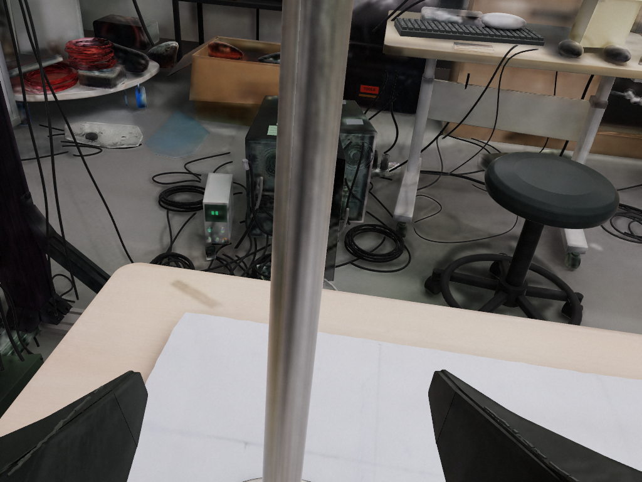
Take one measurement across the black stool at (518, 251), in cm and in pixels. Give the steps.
Real size ≈ 40.7 cm
Endpoints: (502, 304), (550, 154)
Apparent size = sqrt((550 - 502)^2 + (304 - 154)^2) = 157 px
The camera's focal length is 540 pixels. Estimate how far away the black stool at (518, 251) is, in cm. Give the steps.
Depth = focal length * real size / apparent size = 540 * 40.7 / 157 = 140.0 cm
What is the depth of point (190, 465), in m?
0.387
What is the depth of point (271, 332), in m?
0.203
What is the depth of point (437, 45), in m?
1.562
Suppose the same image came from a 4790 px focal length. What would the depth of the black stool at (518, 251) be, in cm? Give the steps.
Depth = focal length * real size / apparent size = 4790 * 40.7 / 157 = 1241.7 cm
